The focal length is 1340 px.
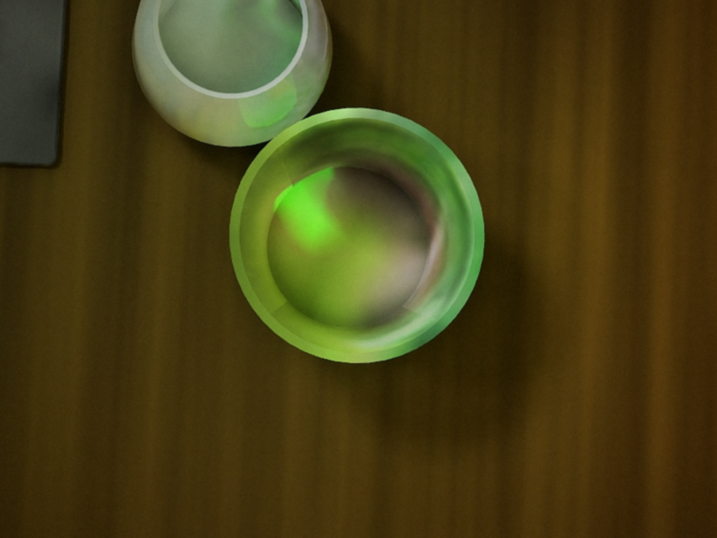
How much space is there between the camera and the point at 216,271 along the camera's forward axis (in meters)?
0.435

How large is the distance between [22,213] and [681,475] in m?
0.231

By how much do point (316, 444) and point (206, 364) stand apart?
4.4cm

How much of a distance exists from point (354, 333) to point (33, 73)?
133 mm

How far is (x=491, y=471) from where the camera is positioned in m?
0.438

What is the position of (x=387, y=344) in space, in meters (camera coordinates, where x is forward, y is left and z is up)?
(0.398, -0.008, -0.022)

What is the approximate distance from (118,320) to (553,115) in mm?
158

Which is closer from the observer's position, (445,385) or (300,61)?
(300,61)

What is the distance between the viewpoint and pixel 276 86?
0.394m

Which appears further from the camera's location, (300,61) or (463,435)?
(463,435)

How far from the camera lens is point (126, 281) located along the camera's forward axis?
0.433 m

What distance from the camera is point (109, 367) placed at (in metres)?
0.430

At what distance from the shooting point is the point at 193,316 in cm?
43.4

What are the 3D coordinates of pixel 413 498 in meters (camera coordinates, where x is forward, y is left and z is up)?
(0.435, -0.018, -0.074)

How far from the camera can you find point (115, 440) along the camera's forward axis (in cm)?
42.9

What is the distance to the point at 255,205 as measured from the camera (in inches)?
16.02
